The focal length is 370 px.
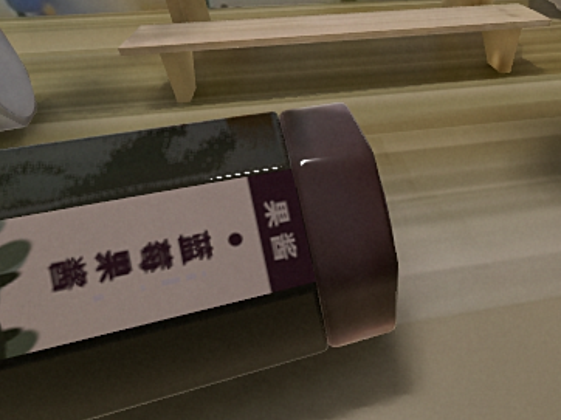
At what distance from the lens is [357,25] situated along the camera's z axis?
0.268 meters

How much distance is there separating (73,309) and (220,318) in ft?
0.090

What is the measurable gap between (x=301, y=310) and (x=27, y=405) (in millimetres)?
61

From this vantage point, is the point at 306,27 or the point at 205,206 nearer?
the point at 205,206

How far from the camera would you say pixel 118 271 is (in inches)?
3.43

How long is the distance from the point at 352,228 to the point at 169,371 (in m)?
0.055

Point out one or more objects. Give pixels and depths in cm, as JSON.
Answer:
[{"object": "dark jam jar", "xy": [98, 296], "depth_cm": 8.7}, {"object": "wooden tiered shelf", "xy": [191, 33], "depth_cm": 28.8}]

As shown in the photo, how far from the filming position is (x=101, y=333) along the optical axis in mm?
86

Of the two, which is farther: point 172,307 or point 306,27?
point 306,27

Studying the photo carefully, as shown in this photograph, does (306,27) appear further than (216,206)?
Yes

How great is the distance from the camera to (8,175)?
0.334ft

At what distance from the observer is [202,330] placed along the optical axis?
8.8cm

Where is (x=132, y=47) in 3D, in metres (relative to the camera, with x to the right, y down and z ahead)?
(-0.085, -0.104, 0.274)

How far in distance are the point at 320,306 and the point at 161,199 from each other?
0.139 ft

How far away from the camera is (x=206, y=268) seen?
0.086 m

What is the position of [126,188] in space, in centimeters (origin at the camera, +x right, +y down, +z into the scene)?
(-2.9, -0.4, 9.0)

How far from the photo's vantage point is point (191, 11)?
0.341 m

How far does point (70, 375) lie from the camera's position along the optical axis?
0.092m
